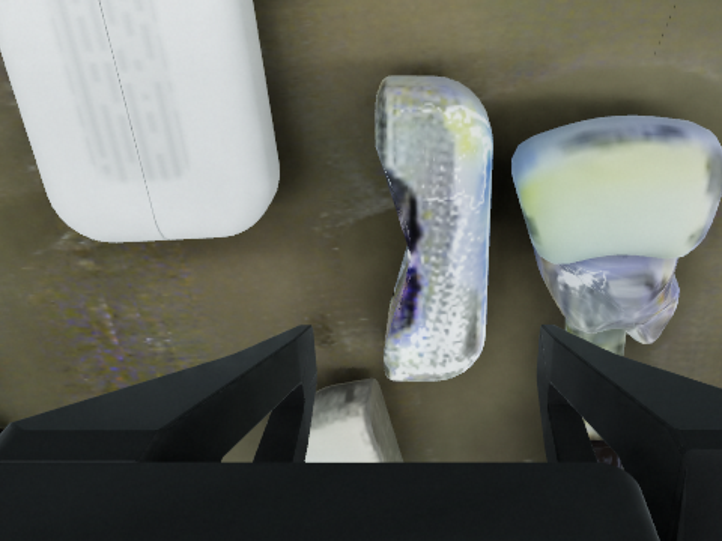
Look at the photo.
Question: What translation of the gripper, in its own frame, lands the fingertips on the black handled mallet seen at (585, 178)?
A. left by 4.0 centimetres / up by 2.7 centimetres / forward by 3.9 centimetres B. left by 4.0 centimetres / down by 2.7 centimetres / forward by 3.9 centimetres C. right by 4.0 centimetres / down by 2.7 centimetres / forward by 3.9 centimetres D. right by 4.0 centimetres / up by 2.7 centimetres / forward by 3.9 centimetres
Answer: D

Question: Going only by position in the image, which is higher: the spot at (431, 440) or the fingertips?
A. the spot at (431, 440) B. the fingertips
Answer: B

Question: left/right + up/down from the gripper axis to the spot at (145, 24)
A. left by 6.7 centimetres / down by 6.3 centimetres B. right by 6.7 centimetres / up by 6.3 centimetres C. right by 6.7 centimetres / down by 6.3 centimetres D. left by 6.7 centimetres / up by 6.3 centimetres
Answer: D

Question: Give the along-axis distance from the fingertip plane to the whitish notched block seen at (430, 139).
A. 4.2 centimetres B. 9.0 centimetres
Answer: A

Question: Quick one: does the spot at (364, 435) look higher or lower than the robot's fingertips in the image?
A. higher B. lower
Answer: B

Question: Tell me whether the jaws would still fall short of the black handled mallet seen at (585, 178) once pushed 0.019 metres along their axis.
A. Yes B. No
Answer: A

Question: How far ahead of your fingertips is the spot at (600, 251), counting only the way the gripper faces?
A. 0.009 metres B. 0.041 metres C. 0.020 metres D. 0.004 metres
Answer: B

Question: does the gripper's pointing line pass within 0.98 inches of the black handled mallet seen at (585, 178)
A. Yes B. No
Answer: B

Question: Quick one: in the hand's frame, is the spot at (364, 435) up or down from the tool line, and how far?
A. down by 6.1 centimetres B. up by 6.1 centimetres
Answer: A

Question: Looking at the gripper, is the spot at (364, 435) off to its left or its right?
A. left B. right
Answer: A

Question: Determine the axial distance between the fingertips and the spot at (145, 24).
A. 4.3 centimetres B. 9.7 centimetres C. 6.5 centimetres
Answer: A

